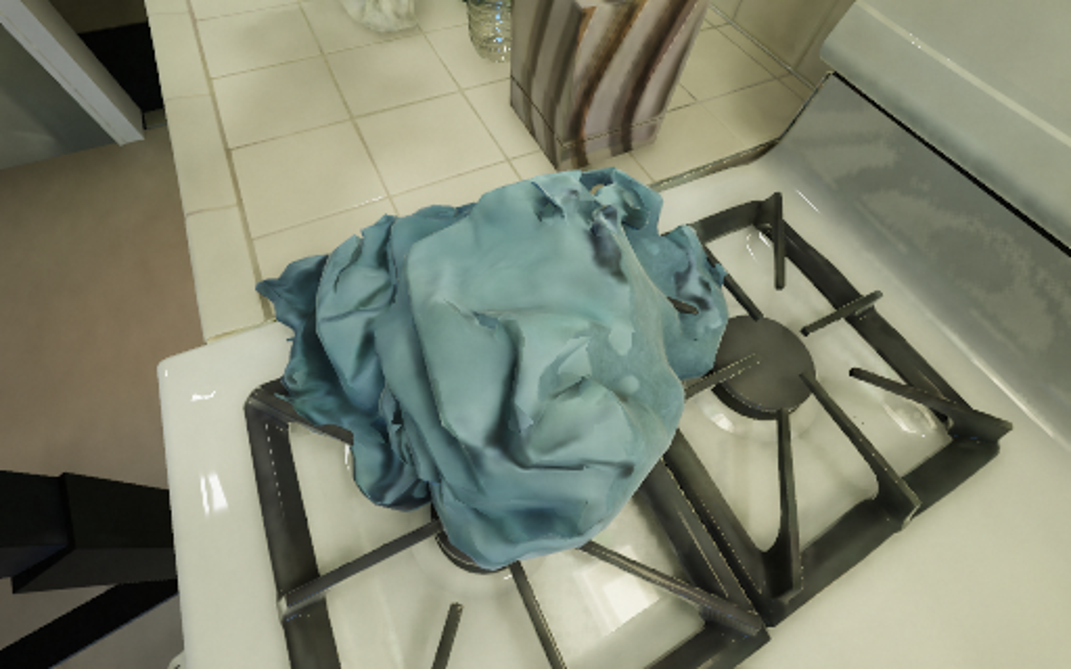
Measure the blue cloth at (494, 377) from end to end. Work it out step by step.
Real span ≈ 27.5 cm
Edge pixels: (312, 424), (727, 319)
Span in pixels = √((727 − 312)² + (424 − 319)²) = 428 px
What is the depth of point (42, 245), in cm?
137.2
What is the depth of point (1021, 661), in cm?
23.4
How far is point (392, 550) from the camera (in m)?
0.208
